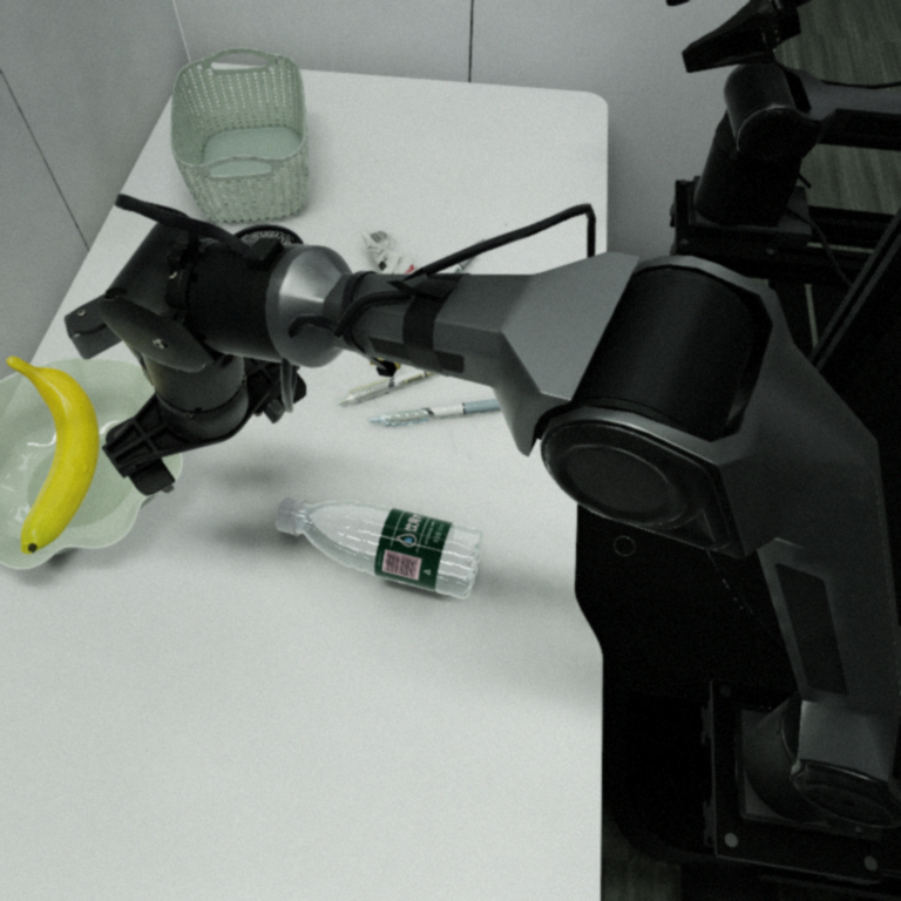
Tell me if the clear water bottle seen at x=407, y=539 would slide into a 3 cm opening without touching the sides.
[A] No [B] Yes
A
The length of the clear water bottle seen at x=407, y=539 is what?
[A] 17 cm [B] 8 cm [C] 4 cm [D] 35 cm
A
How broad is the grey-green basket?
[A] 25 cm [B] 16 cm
B
